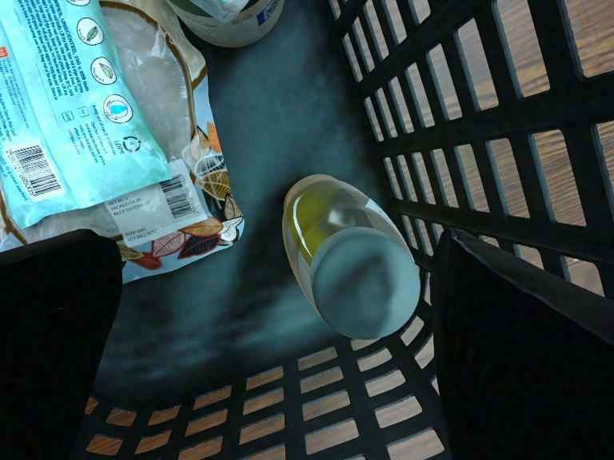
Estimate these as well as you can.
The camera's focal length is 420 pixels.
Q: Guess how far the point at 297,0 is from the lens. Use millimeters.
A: 253 millimeters
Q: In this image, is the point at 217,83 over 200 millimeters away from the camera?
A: Yep
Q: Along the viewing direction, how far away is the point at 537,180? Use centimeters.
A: 11.8 centimeters
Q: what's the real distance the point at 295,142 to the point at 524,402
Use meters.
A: 0.229 meters
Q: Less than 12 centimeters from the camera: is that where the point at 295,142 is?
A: Nope
